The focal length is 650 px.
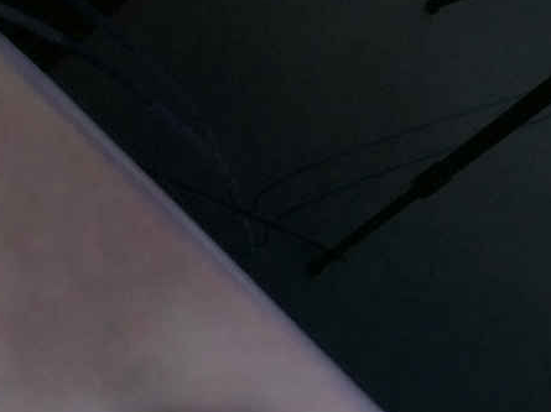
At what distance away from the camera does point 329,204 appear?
1024 mm

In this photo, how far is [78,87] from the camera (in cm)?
102.9

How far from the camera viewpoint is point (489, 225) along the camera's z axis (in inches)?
40.98

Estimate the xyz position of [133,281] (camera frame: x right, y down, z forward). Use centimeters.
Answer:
(-5.2, 2.8, 23.0)

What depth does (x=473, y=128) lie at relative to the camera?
3.528 feet

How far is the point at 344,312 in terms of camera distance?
98.8cm

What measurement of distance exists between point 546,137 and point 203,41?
56.5 cm

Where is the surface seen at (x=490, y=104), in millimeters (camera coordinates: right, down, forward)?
(335, -156, 1083)

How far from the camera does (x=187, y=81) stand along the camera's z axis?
3.440 ft

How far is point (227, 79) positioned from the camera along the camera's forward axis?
3.463 feet

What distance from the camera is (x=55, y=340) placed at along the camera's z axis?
0.22 metres

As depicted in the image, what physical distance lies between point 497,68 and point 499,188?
0.20 metres

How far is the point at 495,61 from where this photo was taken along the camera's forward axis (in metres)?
1.10

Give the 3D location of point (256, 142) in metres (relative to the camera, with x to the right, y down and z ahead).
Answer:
(-0.033, -0.097, 1.036)
